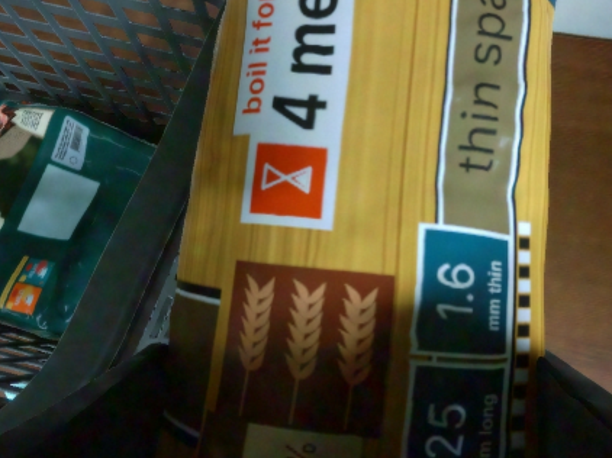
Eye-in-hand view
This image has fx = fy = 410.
**Looking at this photo, is the spot at pixel (593,222) or the spot at pixel (193,176) farther from where the picture was taken?**
The spot at pixel (593,222)

**Which is nearer in depth, the spot at pixel (216,112) or the spot at pixel (106,102)?**
The spot at pixel (216,112)

**Measure the spot at pixel (593,222) to the spot at pixel (216,112), straight line. Report lengths in mm.**
473 mm

**Does the spot at pixel (92,384) lie beyond 180 mm of the camera? True or false?**
False

**How far is the spot at pixel (264,76) from where the picture was taken (mm)?**
86 mm

